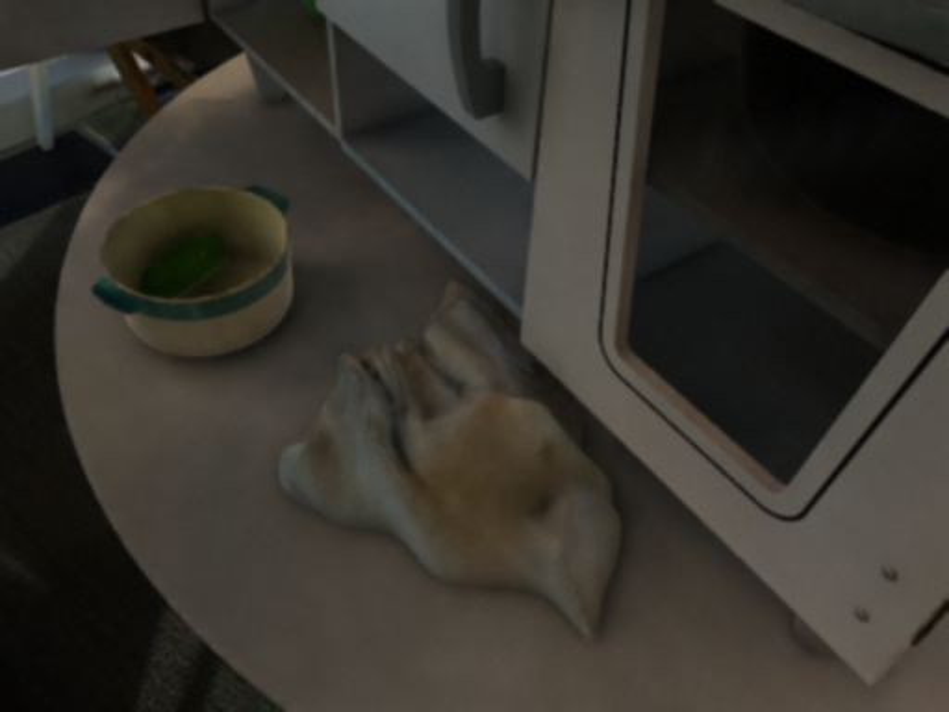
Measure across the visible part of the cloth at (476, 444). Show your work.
Real size ~ 18.5 cm
Edge pixels: (339, 370), (620, 522)
Apparent size = sqrt((620 - 339)**2 + (522 - 370)**2) = 319 px
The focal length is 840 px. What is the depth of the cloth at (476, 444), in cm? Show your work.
Depth = focal length * real size / apparent size = 840 * 18.5 / 319 = 48.7 cm
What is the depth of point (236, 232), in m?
0.642
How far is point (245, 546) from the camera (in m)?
0.480
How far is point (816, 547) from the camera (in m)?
0.359
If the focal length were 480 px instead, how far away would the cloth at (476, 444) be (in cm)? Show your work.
Depth = focal length * real size / apparent size = 480 * 18.5 / 319 = 27.8 cm
